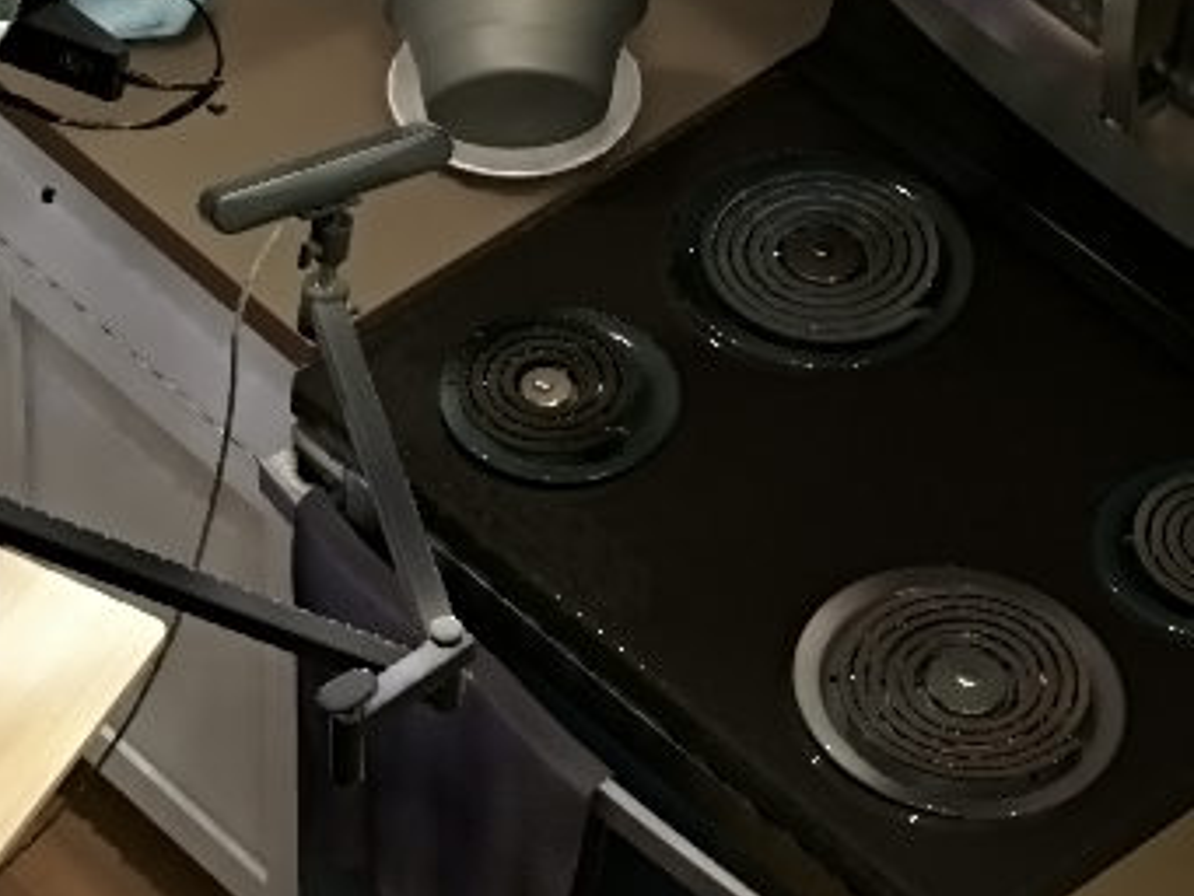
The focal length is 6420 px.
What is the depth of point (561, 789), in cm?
479.1
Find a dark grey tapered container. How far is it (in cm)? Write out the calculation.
Position in the image: (470, 26)
Edges: (395, 33), (630, 33)
Span in pixels = 630 - 395 = 235 px
True span ~ 18.6 cm
Distance from the camera = focal length * true span / span in pixels = 6420 * 18.6 / 235 = 508.1 cm
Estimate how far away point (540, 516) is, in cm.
487.3
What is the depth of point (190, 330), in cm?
516.7
